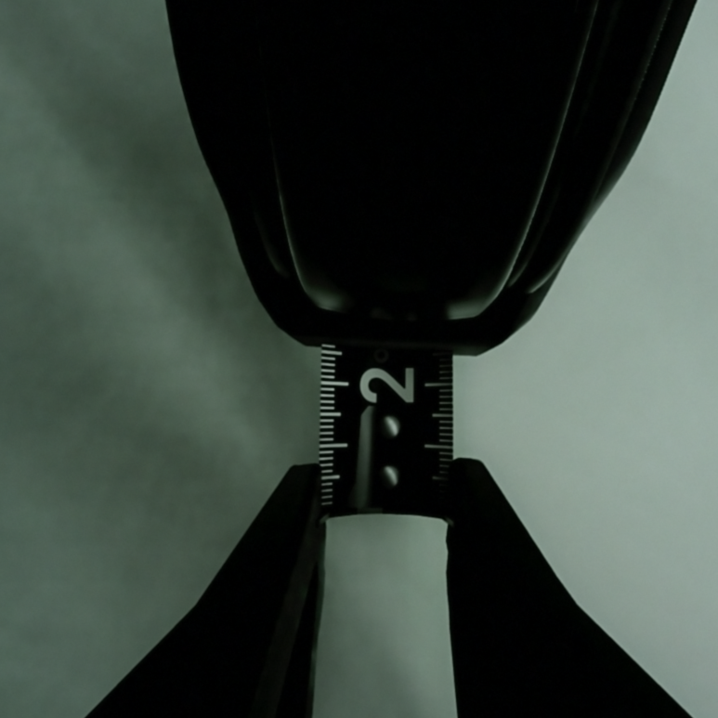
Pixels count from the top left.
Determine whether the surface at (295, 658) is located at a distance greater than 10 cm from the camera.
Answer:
No.
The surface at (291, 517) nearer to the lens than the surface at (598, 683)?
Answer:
No.
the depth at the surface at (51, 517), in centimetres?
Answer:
14.8 cm.
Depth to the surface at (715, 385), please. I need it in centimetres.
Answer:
13.5 cm.
